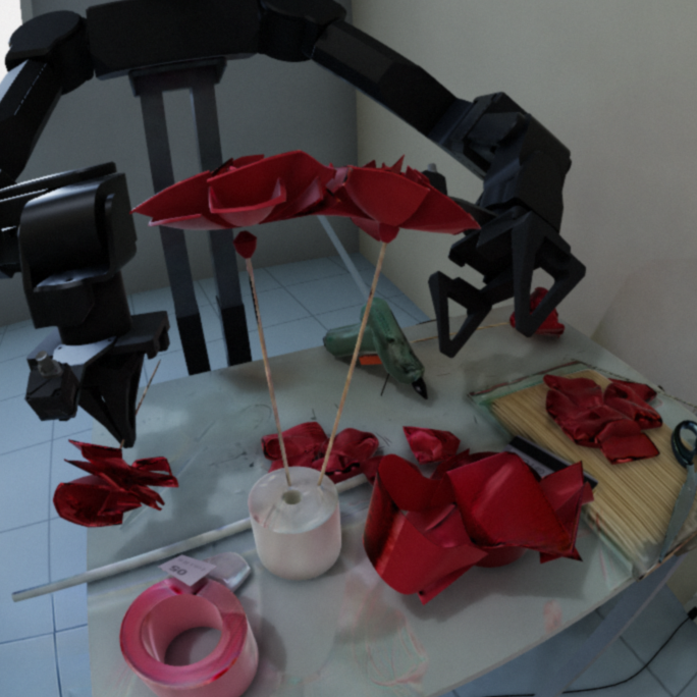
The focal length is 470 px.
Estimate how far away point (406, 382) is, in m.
0.445
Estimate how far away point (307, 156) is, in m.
0.180
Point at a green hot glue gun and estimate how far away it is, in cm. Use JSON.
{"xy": [383, 326], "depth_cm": 44.1}
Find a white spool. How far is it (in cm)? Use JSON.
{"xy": [284, 530], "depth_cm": 27.5}
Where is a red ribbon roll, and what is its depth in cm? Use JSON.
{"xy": [480, 508], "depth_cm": 24.9}
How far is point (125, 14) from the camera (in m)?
0.526
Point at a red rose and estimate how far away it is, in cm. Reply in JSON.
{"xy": [108, 479], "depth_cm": 27.7}
